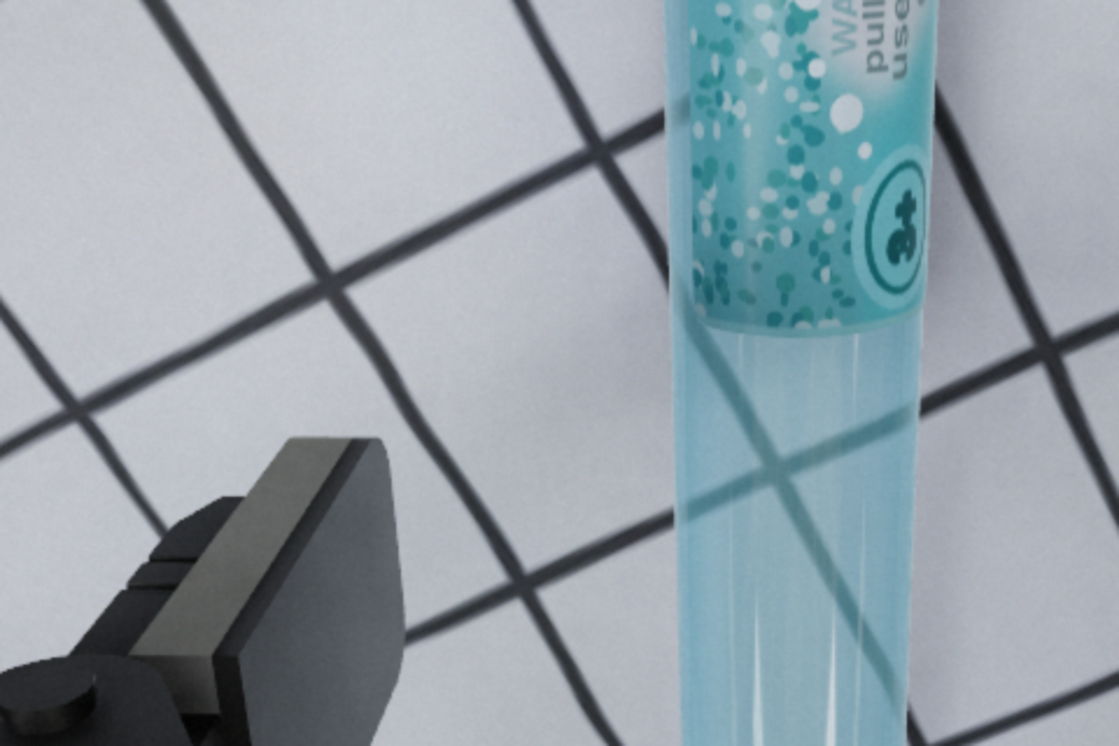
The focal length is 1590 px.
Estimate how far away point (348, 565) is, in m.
0.12
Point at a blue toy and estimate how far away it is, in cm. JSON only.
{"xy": [826, 273], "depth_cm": 16.4}
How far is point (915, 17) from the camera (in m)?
0.16
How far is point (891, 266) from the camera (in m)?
0.17
